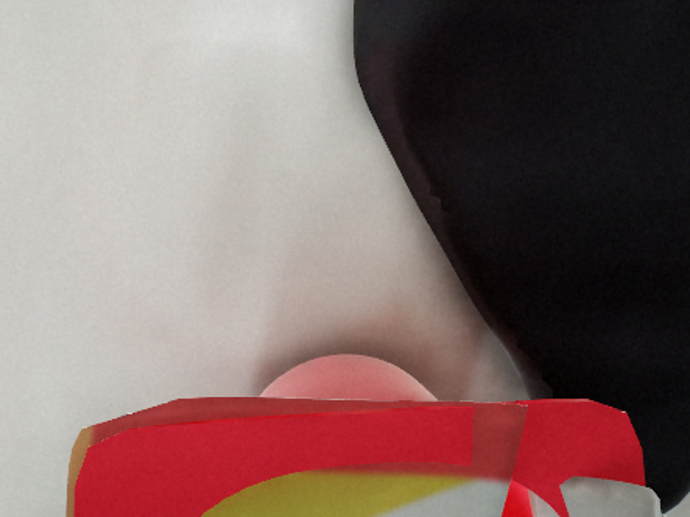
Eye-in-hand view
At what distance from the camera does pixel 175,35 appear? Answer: 0.101m.
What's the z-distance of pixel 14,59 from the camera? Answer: 0.098m.
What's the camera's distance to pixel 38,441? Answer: 0.101m.
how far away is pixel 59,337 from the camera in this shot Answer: 0.100m.
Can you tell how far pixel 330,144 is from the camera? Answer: 0.104m.
